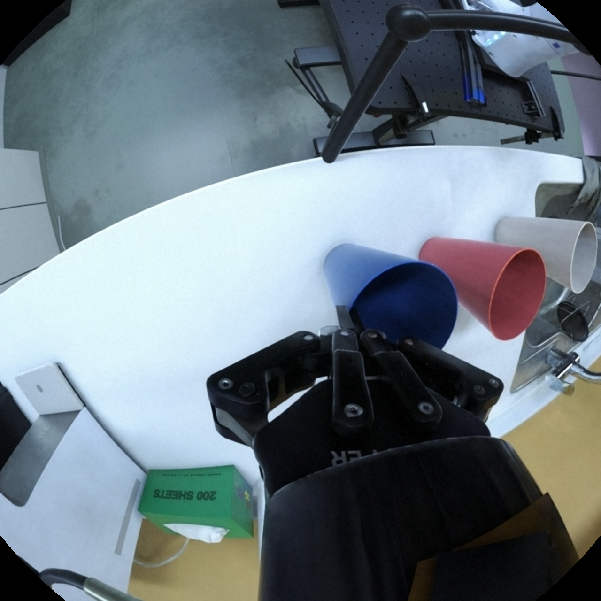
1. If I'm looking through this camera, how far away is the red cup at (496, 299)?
Looks like 24.4 centimeters.
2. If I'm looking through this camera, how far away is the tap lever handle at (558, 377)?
Looks like 39.2 centimeters.
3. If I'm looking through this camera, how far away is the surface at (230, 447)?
Looks like 41.2 centimeters.
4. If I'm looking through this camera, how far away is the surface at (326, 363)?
Looks like 12.4 centimeters.
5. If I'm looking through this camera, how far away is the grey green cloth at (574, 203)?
Looks like 33.7 centimeters.
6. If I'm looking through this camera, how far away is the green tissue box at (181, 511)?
Looks like 33.2 centimeters.
